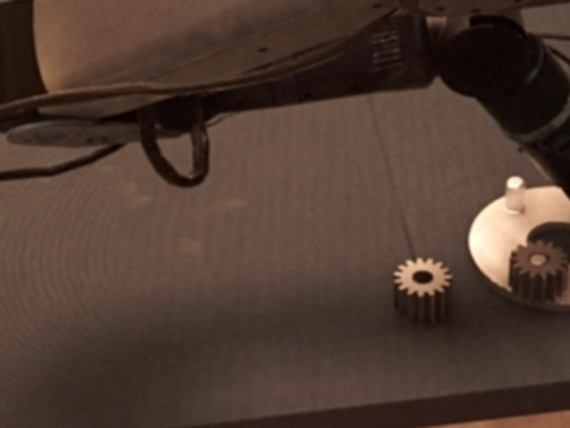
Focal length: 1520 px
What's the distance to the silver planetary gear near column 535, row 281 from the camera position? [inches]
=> about 42.8 in
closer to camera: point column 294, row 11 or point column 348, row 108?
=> point column 294, row 11
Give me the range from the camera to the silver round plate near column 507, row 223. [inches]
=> about 46.1 in
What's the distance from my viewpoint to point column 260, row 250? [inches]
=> about 46.3 in
